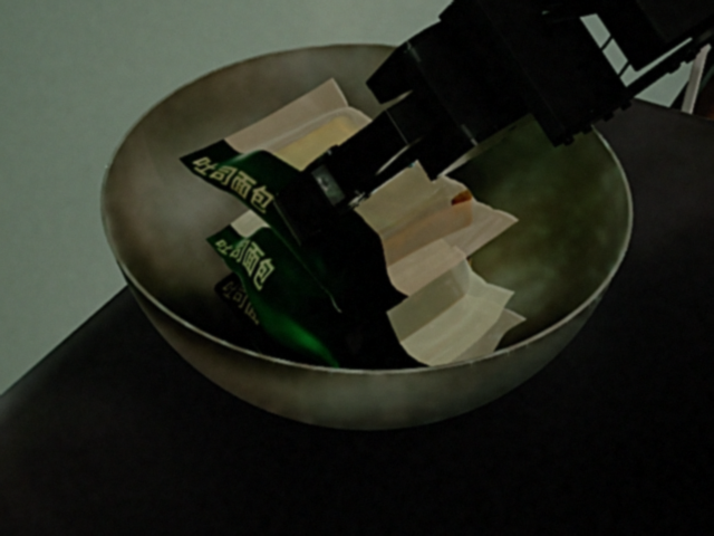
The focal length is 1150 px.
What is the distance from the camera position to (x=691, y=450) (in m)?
0.66

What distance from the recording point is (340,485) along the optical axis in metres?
0.64

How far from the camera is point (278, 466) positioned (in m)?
0.65

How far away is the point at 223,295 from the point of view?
2.274ft

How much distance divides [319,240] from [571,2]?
19.1 cm

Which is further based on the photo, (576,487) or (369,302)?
(576,487)

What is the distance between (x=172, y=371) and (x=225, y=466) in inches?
3.24

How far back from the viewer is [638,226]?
0.81m

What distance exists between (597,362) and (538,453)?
0.09 metres

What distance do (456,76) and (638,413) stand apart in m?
0.29

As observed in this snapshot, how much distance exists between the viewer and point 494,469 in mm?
650

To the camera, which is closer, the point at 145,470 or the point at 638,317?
the point at 145,470

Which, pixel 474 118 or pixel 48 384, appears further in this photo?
pixel 48 384

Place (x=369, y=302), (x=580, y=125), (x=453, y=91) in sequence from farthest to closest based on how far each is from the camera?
(x=369, y=302) → (x=453, y=91) → (x=580, y=125)

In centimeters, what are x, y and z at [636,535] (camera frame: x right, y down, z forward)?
(15.0, 14.4, 61.8)

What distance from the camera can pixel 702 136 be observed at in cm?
89.5

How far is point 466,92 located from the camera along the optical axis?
0.48 meters

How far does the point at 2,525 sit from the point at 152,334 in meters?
0.16

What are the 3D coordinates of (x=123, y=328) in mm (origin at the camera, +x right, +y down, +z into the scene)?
(-148, 38, 726)

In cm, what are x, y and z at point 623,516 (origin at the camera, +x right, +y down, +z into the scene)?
(14.5, 13.6, 62.7)

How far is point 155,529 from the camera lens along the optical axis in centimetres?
61.7

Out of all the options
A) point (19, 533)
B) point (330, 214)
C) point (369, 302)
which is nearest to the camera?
point (330, 214)

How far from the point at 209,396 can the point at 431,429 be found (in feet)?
0.44
